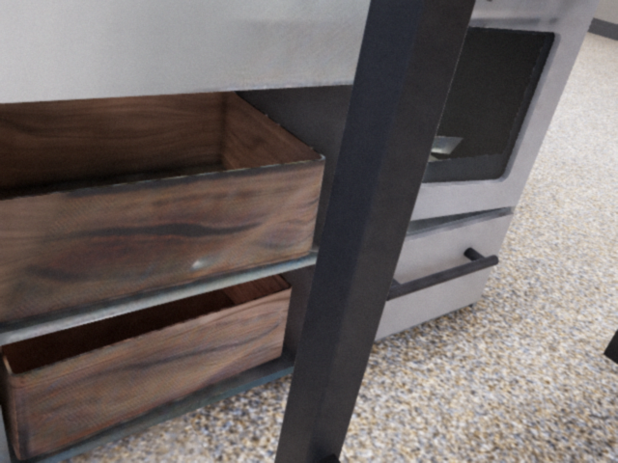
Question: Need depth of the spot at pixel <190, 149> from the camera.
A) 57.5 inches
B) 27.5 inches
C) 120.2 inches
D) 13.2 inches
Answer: B)

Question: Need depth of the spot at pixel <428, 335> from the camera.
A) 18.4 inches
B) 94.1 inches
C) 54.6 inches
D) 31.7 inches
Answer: D)

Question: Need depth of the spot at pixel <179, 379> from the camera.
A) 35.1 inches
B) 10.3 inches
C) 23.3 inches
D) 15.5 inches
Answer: C)

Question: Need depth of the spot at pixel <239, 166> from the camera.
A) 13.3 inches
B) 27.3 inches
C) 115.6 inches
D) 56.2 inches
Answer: B)

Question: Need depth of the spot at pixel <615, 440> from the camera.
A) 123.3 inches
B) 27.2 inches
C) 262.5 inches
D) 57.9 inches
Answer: B)

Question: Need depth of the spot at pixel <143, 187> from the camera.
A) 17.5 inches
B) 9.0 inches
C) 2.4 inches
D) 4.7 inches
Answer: A)

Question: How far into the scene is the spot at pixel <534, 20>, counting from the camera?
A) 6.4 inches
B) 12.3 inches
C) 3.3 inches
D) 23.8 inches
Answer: D)

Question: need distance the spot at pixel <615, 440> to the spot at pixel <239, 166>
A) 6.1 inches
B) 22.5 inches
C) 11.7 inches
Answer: B)

